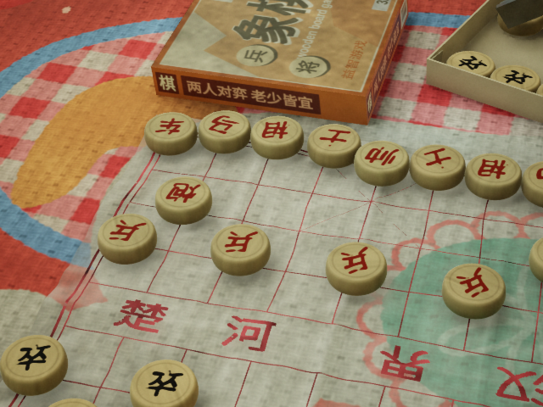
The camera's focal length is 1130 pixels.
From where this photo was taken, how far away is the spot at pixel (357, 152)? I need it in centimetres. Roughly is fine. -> 59 centimeters
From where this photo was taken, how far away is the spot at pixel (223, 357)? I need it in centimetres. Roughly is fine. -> 50 centimeters
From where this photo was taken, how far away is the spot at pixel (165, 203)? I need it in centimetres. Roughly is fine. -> 56 centimeters
